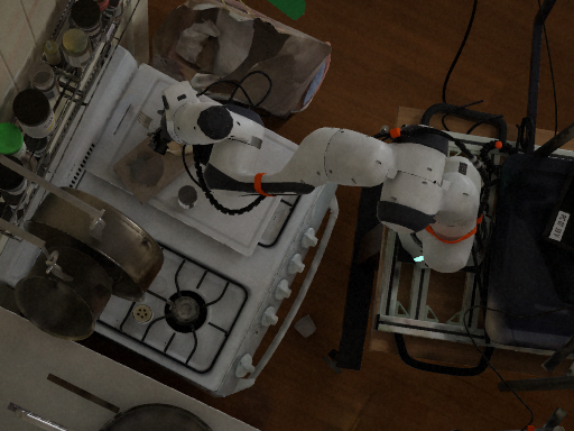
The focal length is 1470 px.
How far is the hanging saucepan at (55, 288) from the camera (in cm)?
255.5
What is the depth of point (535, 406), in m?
4.436
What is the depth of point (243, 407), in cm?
435.9
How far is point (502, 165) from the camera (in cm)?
342.8
